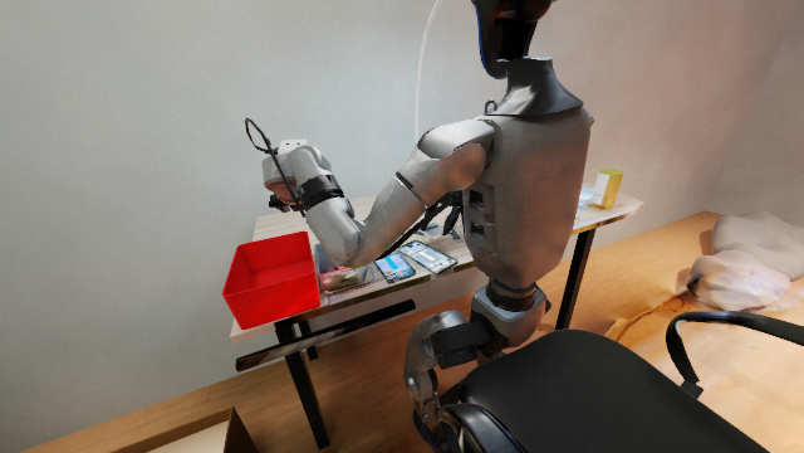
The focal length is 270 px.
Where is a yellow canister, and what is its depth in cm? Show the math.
Position in the image: (609, 183)
Opposite edges: (601, 208), (612, 169)
Size in the image = √((612 − 601)² + (208 − 169)²) = 41 px
Actual size ≈ 12.7 cm
Depth = focal length × actual size / size in the image = 270 × 12.7 / 41 = 83.6 cm
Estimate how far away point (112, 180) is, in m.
0.827
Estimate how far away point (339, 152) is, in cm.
105.2
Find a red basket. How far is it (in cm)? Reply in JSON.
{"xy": [254, 293], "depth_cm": 47.8}
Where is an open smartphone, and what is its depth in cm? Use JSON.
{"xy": [388, 271], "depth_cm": 63.7}
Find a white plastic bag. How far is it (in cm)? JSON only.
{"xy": [745, 273], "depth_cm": 142.5}
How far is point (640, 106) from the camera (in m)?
1.608
